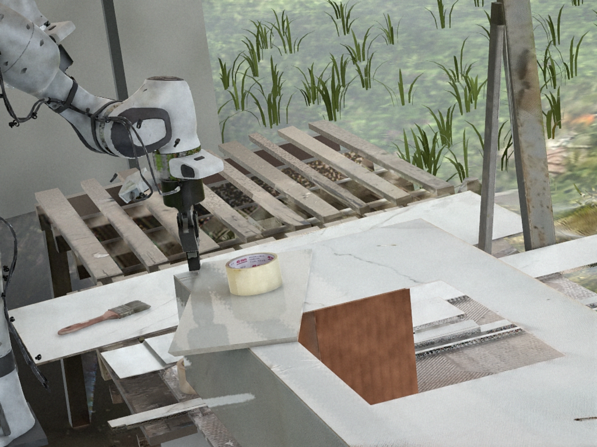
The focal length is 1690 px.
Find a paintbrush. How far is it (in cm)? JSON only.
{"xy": [126, 309], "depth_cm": 391.2}
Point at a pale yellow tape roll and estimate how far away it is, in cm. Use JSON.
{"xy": [253, 278], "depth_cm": 283.4}
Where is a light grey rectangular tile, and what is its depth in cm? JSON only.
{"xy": [213, 303], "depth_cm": 282.9}
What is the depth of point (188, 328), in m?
2.72
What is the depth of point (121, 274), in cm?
425.2
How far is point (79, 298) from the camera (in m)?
4.09
